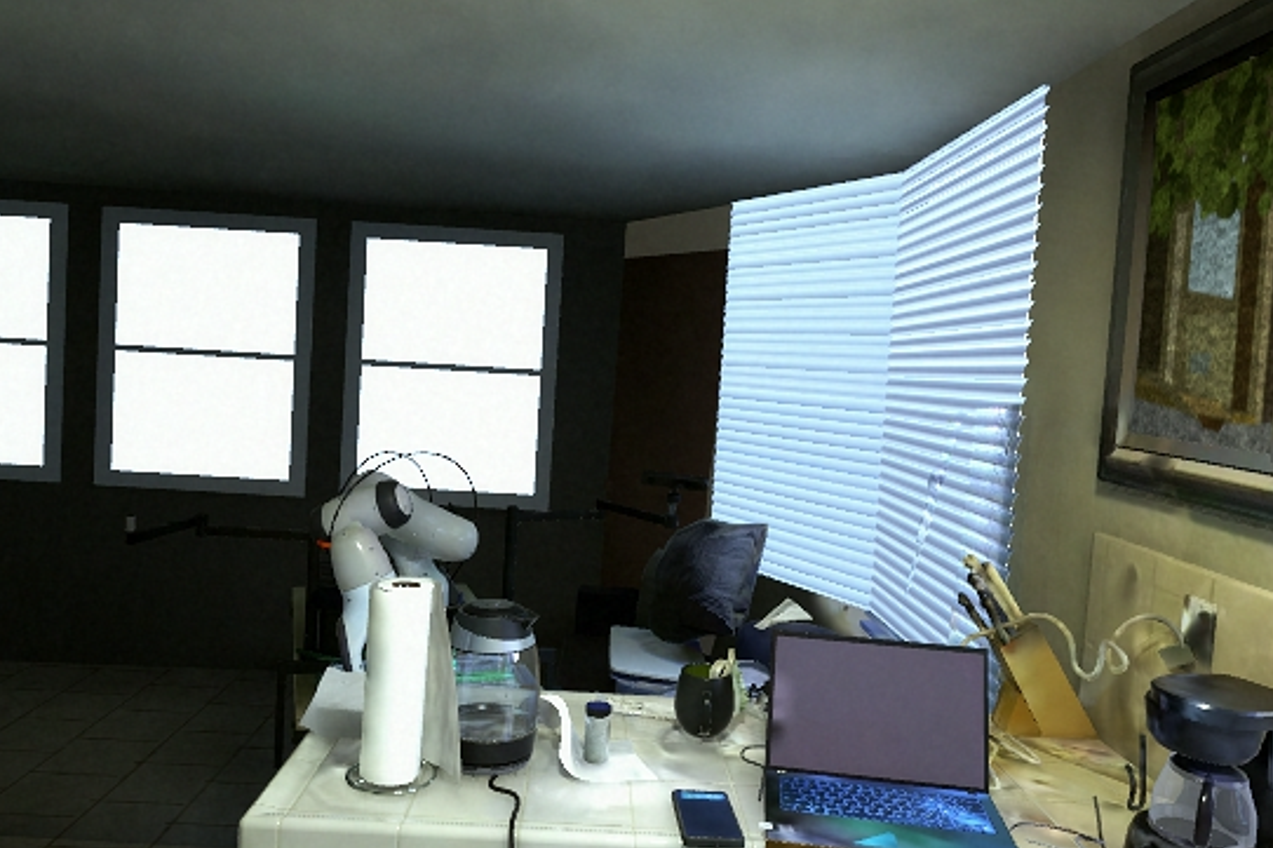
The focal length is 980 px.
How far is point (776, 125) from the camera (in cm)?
261.0
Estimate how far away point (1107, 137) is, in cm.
187.8
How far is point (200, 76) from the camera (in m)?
2.464
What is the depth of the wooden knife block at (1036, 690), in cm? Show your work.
Actual span ≈ 15.7 cm
Edges: (991, 715), (1066, 675)
Span in pixels = √((1066 − 991)² + (715 − 675)²) = 85 px
Distance = focal length × actual span ÷ span in pixels = 980 × 15.7 ÷ 85 = 181.0 cm
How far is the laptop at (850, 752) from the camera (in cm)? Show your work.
Actual span ≈ 32.7 cm
Edges: (765, 745), (988, 765)
Span in pixels = √((988 − 765)² + (765 − 745)²) = 224 px
Distance = focal length × actual span ÷ span in pixels = 980 × 32.7 ÷ 224 = 143.1 cm
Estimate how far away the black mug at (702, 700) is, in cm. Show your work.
Actual span ≈ 10.1 cm
Edges: (674, 700), (735, 700)
Span in pixels = 735 − 674 = 61 px
Distance = focal length × actual span ÷ span in pixels = 980 × 10.1 ÷ 61 = 162.3 cm
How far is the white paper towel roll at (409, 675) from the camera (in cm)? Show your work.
Actual span ≈ 28.7 cm
Edges: (409, 577), (409, 782)
Span in pixels = 782 − 577 = 205 px
Distance = focal length × actual span ÷ span in pixels = 980 × 28.7 ÷ 205 = 137.2 cm
